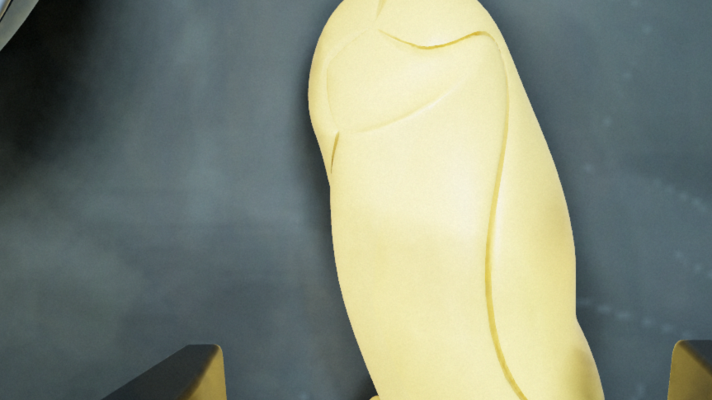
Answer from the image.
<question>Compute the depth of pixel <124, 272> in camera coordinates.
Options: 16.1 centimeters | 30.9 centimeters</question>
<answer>16.1 centimeters</answer>
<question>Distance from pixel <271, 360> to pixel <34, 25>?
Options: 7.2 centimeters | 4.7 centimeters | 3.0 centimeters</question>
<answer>7.2 centimeters</answer>
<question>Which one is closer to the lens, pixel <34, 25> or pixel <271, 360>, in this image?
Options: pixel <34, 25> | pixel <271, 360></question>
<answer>pixel <34, 25></answer>
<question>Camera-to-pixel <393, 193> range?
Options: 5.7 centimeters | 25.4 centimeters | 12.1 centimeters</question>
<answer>12.1 centimeters</answer>
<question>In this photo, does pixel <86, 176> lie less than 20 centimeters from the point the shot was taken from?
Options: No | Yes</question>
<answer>Yes</answer>
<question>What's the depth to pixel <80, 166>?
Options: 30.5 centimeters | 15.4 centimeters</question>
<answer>15.4 centimeters</answer>
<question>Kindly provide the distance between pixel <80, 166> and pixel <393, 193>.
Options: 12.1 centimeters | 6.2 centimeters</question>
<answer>6.2 centimeters</answer>
